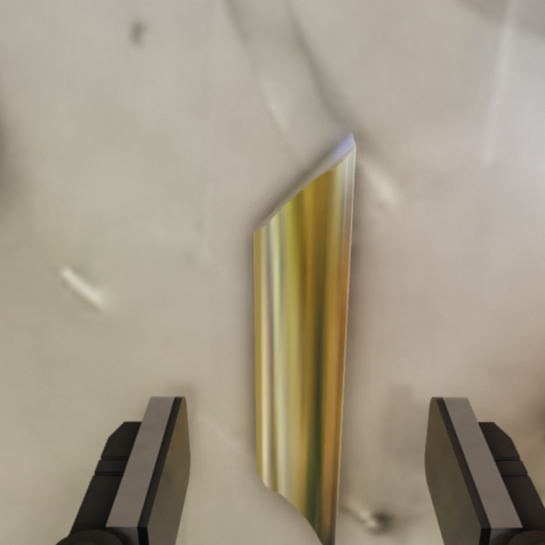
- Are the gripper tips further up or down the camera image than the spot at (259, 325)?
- In the camera image, the gripper tips appear further down.
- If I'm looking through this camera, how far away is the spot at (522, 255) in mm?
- Estimated at 166 millimetres.
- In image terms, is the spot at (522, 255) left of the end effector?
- no
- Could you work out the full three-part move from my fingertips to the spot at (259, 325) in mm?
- I'd say 12 millimetres left, 9 millimetres up and 33 millimetres forward.
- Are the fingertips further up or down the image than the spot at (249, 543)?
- In the image, the fingertips appear further up.
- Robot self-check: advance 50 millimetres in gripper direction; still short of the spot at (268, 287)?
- no
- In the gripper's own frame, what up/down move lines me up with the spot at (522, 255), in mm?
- The gripper's vertical error to the spot at (522, 255), expressed in its own frame, is 25 millimetres up.
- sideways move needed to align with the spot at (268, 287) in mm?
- Roughly 9 millimetres left.
